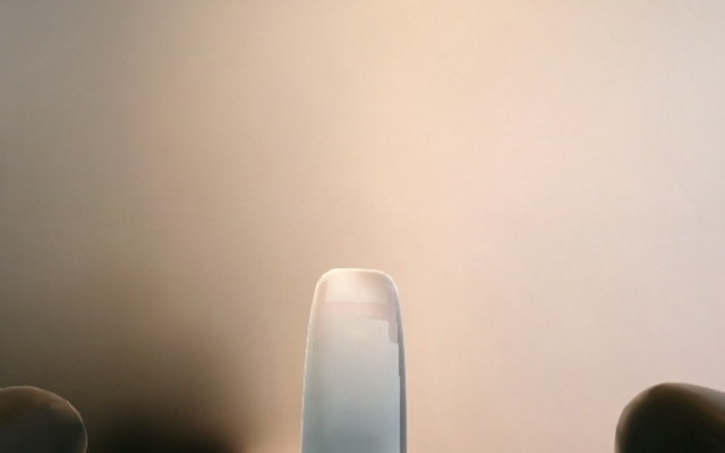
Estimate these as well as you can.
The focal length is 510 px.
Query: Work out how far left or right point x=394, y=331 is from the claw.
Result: Right 10 millimetres
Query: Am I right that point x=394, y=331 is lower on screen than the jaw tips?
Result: No
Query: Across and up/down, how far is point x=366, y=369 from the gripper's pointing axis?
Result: Right 3 millimetres, down 12 millimetres
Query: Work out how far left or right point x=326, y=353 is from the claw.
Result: Left 6 millimetres
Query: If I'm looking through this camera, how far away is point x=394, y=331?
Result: 123 millimetres
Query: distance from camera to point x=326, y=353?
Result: 117 millimetres
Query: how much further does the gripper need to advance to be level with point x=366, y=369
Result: 35 millimetres
